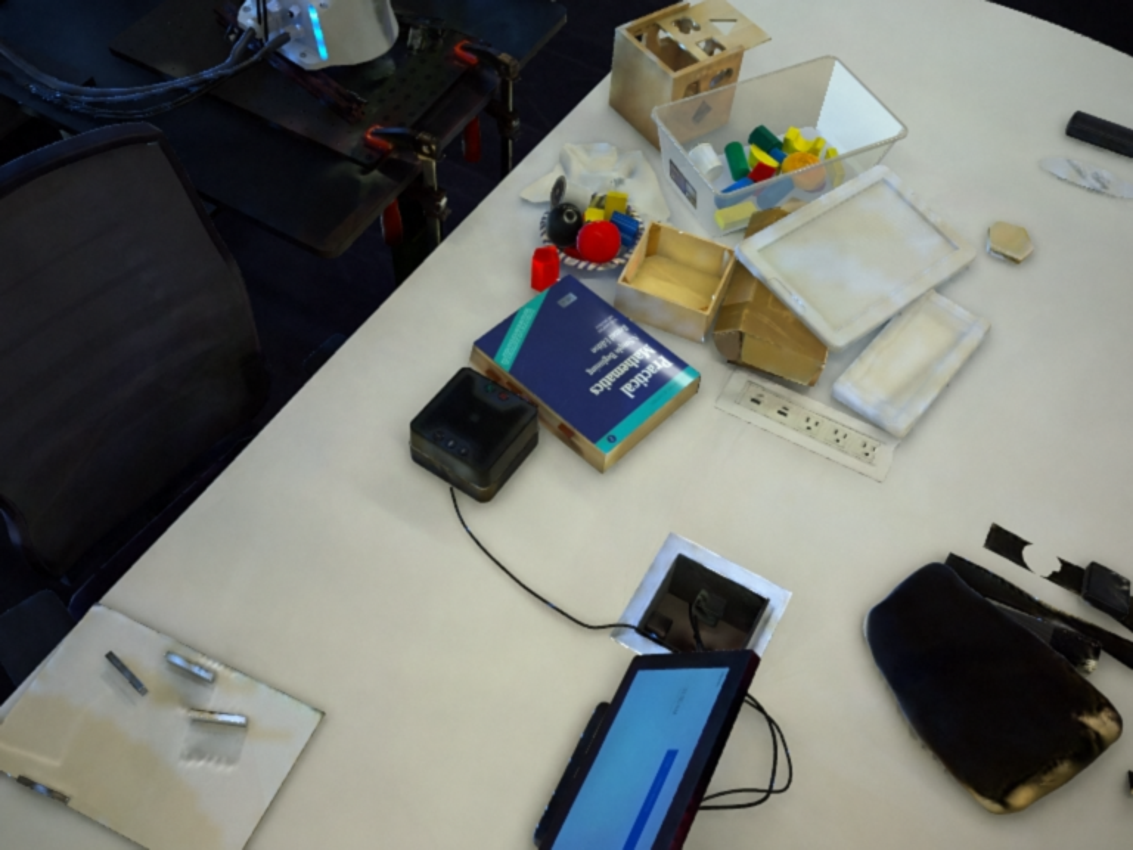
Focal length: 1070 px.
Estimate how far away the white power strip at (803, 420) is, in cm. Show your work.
Real span ≈ 23.6 cm
Endpoints: (724, 385), (892, 461)
Apparent span = sqrt((892 - 724)^2 + (461 - 385)^2) = 184 px
Depth = focal length * real span / apparent span = 1070 * 23.6 / 184 = 137.2 cm
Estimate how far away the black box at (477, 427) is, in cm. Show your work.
Real span ≈ 13.6 cm
Endpoints: (444, 481), (503, 386)
Apparent span = sqrt((503 - 444)^2 + (481 - 386)^2) = 112 px
Depth = focal length * real span / apparent span = 1070 * 13.6 / 112 = 129.9 cm
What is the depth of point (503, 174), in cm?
166.1
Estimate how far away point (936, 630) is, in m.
1.191
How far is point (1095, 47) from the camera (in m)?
1.889
